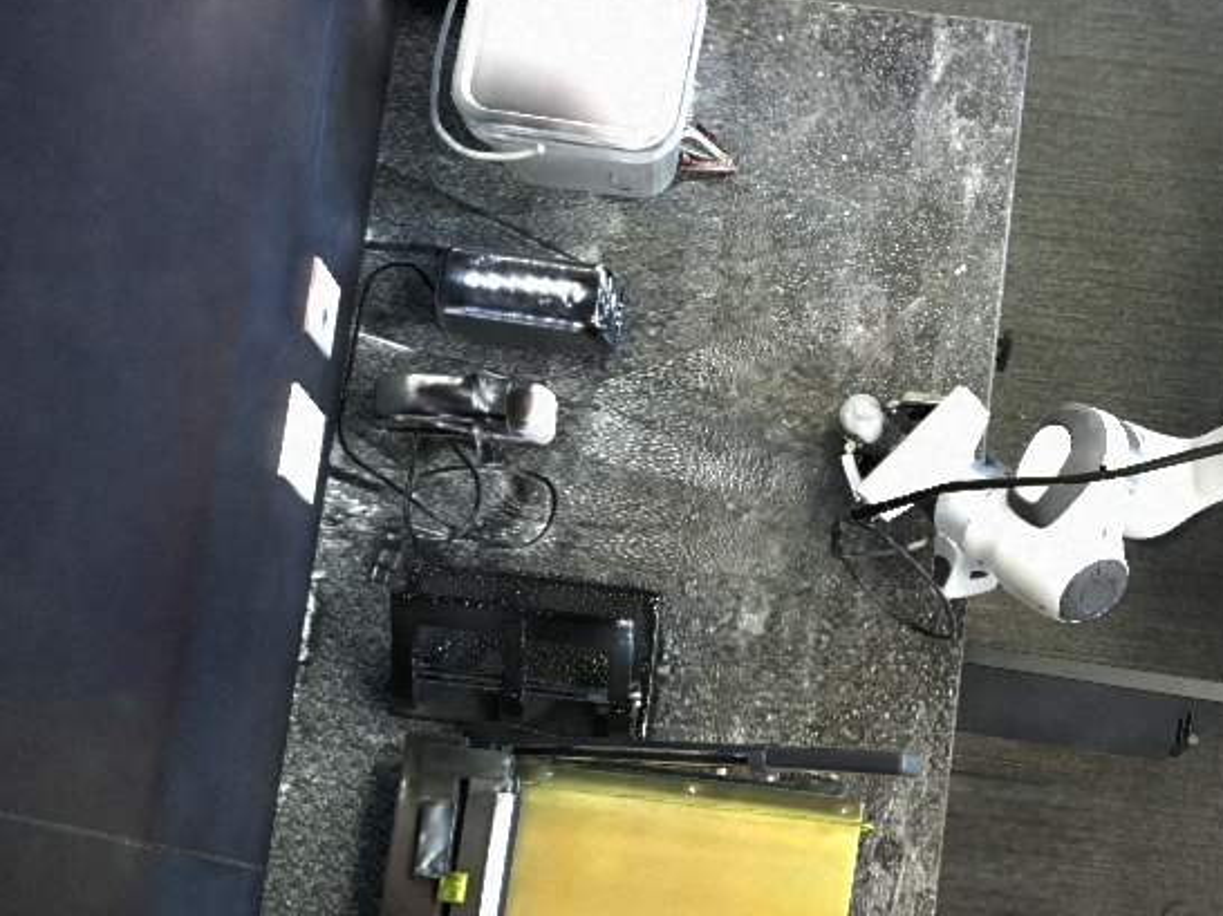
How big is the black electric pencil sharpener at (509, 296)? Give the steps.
Real size ≈ 17.7 cm
Edge pixels: (436, 287), (622, 312)
Apparent size = √((622 − 436)² + (312 − 287)²) = 188 px
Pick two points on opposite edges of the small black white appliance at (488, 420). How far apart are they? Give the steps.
Real size ≈ 17.0 cm
Edge pixels: (372, 410), (555, 426)
Apparent size = √((555 − 372)² + (426 − 410)²) = 184 px
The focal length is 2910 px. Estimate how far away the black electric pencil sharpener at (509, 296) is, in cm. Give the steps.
Depth = focal length × real size / apparent size = 2910 × 17.7 / 188 = 274.0 cm
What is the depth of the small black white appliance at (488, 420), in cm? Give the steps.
Depth = focal length × real size / apparent size = 2910 × 17.0 / 184 = 268.9 cm
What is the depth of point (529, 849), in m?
2.624
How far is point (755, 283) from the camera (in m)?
2.788
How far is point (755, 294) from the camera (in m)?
2.786
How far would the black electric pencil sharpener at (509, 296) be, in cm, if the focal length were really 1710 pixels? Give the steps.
Depth = focal length × real size / apparent size = 1710 × 17.7 / 188 = 161.0 cm
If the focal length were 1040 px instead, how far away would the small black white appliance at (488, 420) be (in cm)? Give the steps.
Depth = focal length × real size / apparent size = 1040 × 17.0 / 184 = 96.1 cm
